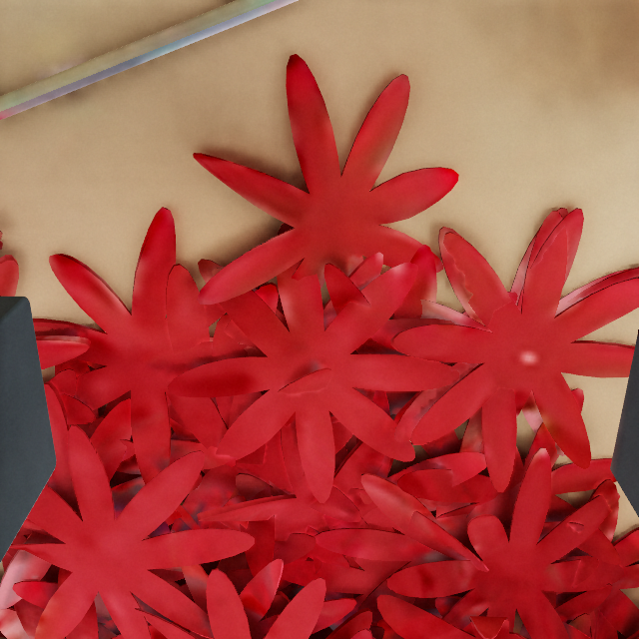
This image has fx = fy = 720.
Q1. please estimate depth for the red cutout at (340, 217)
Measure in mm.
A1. 152mm.

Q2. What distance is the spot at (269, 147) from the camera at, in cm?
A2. 14.7cm.

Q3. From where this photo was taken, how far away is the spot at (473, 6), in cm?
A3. 13.6cm.

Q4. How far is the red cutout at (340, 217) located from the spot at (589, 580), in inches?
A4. 4.5in.

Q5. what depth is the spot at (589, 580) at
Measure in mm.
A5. 185mm.

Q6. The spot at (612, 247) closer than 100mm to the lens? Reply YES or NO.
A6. NO.

